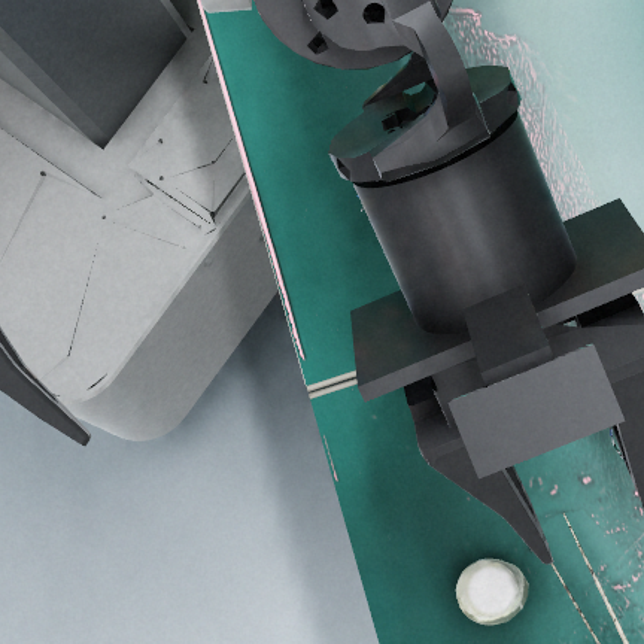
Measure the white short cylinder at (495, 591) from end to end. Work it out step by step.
Physical size ≈ 2.8 cm
Opposite edges: (456, 591), (529, 591)
Apparent size = 529 - 456 = 73 px
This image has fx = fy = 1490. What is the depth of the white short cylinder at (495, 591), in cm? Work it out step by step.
Distance from the camera = focal length * physical size / apparent size = 1490 * 2.8 / 73 = 57.2 cm
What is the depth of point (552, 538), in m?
0.577
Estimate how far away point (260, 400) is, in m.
1.380
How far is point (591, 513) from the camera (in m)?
0.576
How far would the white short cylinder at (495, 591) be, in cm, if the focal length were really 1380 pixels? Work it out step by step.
Distance from the camera = focal length * physical size / apparent size = 1380 * 2.8 / 73 = 52.9 cm
